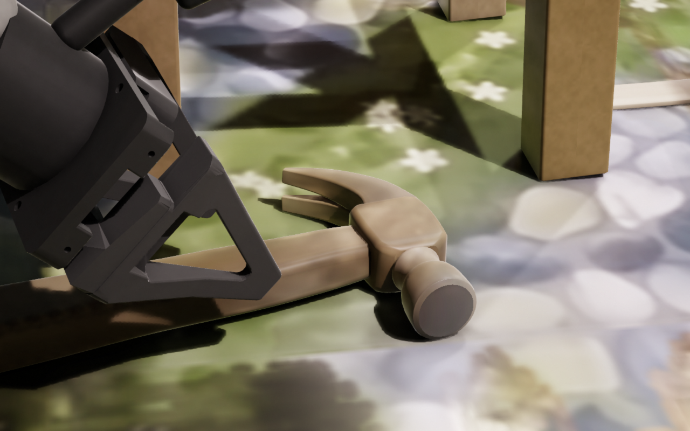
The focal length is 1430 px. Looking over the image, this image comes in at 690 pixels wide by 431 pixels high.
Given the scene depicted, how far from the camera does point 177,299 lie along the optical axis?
583 mm

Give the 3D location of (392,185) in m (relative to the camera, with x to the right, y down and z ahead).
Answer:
(0.022, -0.014, 0.651)

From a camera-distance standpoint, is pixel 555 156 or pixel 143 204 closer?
pixel 143 204

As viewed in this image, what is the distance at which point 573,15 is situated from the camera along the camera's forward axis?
0.664m

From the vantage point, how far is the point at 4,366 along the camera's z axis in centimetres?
56.6

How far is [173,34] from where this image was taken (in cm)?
64.5

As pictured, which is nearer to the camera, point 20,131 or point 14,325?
point 20,131

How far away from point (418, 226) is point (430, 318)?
50 millimetres

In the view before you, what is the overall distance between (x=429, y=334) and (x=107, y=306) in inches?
5.23

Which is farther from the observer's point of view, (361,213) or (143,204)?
(361,213)

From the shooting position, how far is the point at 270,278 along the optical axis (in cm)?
56.0

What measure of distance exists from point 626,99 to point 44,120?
1.262 ft

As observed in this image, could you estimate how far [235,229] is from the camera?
53.1 centimetres

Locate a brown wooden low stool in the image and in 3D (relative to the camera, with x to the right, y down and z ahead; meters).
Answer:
(578,122), at (0.114, -0.045, 0.696)

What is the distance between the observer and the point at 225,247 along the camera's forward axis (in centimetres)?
61.3

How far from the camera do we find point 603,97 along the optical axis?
0.691 metres

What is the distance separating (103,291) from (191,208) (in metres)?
0.043

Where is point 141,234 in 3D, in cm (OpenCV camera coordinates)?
(-7.1, 0.7, 50.3)
